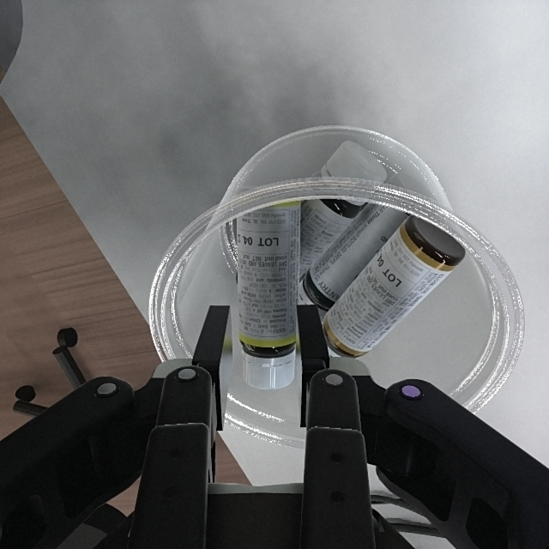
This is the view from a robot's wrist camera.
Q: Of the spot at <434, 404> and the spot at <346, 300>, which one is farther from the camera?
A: spot at <346, 300>
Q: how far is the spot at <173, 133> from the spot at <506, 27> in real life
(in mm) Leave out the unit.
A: 125
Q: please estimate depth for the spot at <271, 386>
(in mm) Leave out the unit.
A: 179
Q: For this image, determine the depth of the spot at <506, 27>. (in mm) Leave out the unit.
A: 153
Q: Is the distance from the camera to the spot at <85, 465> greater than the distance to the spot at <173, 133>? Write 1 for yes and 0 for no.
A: 0
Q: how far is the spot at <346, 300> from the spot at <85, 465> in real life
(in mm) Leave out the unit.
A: 105
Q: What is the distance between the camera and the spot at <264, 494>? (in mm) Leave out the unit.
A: 88
